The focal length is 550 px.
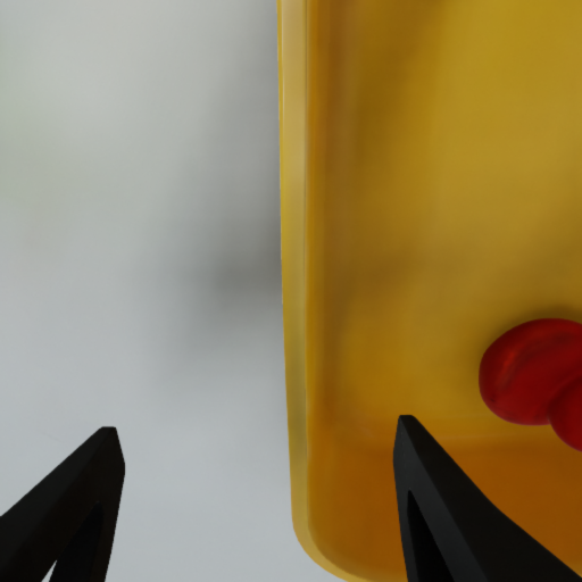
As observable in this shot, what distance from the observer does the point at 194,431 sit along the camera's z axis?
23.6cm

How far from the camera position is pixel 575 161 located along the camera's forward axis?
0.176 metres

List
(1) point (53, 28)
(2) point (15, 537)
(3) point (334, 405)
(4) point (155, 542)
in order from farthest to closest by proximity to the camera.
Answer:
1. (4) point (155, 542)
2. (3) point (334, 405)
3. (1) point (53, 28)
4. (2) point (15, 537)

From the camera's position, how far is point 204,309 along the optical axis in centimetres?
20.2

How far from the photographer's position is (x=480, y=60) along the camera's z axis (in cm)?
15.7

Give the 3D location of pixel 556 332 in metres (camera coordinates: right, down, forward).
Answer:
(0.094, 0.015, 0.196)

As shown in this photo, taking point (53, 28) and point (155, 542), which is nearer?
point (53, 28)

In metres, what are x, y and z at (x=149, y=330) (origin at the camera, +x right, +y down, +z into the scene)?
(-0.053, 0.015, 0.205)

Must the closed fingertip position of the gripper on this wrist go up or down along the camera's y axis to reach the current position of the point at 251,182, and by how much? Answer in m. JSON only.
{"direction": "up", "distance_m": 0.067}

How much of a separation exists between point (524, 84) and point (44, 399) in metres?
0.205

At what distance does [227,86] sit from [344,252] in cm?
6.6

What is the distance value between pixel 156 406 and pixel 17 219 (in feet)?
0.301

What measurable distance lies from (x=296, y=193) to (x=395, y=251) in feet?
0.292

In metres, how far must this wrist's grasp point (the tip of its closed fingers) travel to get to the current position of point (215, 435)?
0.125

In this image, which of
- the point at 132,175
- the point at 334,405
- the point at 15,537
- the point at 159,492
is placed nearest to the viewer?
the point at 15,537

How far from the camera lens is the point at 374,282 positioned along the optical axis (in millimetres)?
196

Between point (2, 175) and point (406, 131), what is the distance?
0.124 m

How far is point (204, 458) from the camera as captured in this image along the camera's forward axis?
0.806 feet

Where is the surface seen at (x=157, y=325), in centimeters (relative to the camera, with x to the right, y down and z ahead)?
(-4.9, 1.3, 20.4)

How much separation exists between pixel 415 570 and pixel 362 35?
131mm

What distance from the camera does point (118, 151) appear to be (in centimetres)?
16.8

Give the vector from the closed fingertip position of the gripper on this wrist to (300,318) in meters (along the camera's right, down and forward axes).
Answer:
(0.009, -0.026, 0.005)

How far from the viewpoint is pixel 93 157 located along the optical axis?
0.552ft

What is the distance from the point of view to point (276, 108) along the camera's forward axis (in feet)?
0.537

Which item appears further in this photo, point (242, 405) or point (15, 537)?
point (242, 405)

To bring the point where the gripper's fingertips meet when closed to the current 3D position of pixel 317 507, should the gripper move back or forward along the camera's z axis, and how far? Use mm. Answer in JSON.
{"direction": "forward", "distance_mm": 66}

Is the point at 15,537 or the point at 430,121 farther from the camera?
the point at 430,121
